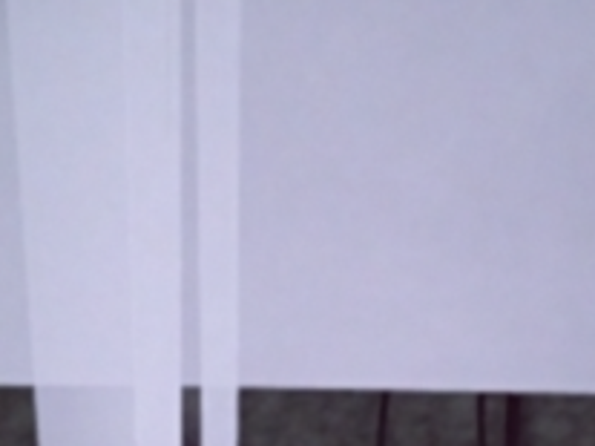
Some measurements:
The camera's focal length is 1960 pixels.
If I drew a straight line from the spot at column 386, row 375 to the spot at column 398, row 153, how long would it be, in centimetres? Just the number. -> 5.1
In three-dimensional space, how far apart are the spot at column 484, row 384 and the spot at column 472, row 18, in centimetres? Just the number. -> 8.5
I need to know: is the spot at column 472, row 18 over 20cm from the camera? Answer yes or no. -> yes
Looking at this photo, what's the depth of the spot at column 245, row 197, in centimetres? Just the number. -> 35.7
